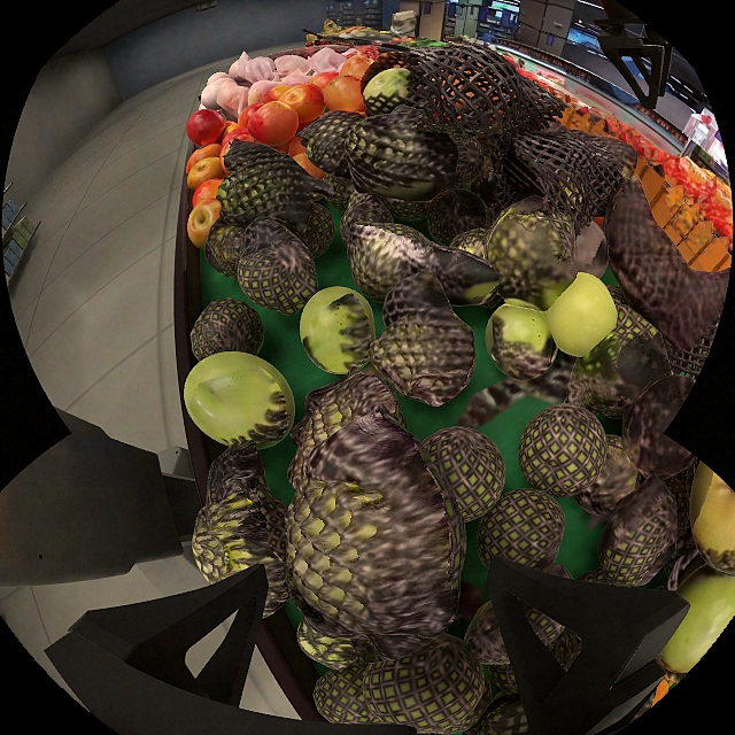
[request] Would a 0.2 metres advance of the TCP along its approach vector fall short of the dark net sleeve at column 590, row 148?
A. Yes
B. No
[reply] B
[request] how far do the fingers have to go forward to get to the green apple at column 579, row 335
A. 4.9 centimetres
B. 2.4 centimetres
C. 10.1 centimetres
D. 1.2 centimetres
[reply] C
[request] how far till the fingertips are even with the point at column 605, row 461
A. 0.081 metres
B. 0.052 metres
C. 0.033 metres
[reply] A
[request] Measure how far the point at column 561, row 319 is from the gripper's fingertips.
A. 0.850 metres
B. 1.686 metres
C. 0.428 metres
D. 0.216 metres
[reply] D
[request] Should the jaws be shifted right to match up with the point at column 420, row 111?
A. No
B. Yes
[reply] B
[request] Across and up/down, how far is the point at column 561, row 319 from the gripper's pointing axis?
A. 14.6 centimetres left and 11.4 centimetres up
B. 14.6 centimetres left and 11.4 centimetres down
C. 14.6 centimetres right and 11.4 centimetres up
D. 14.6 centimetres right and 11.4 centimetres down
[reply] C
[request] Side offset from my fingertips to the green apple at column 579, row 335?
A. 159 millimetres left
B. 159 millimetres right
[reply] B
